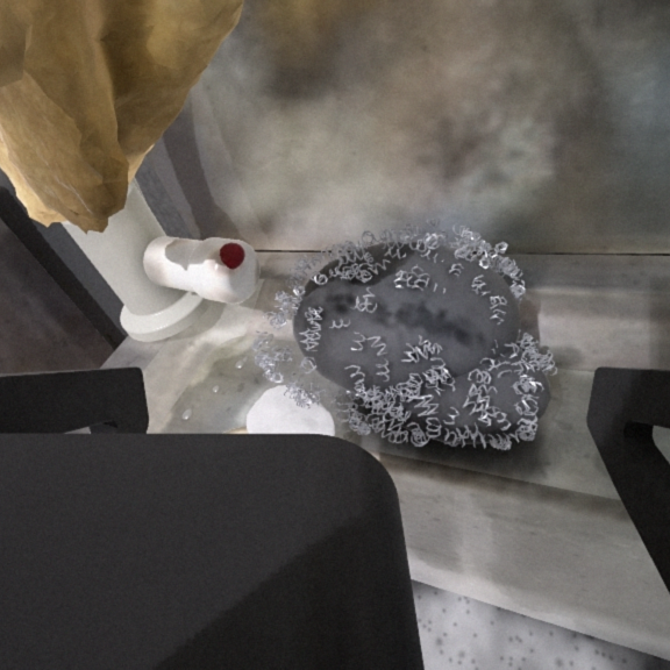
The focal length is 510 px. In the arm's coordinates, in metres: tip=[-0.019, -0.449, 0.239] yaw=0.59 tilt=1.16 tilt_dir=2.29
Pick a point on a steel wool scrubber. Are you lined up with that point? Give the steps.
Steel wool scrubber: pixel (442, 366)
Spot straight below the gripper: (465, 636)
Offset right in the image ≈ 0.016 m (measured in the arm's xy plane; from this camera angle, the point appears left of the landing spot)
Offset up in the image ≈ 0.028 m
Image right, in the arm's axes = (cos(yaw), sin(yaw)) = (cos(0.59), sin(0.59)) = (0.831, 0.556)
Image up, in the arm's axes = (-sin(yaw), cos(yaw)) = (-0.556, 0.831)
Move = offset right × image right + offset up × image up = 0.016 × (0.831, 0.556) + 0.028 × (-0.556, 0.831) = (-0.002, 0.032) m
Target = tip + move = (-0.019, -0.449) + (-0.002, 0.032) = (-0.021, -0.417) m
Length of the move = √((-0.002)² + 0.032²) = 0.032 m
Lined up (within 0.02 m)? 0.032 ≥ 0.02, so no
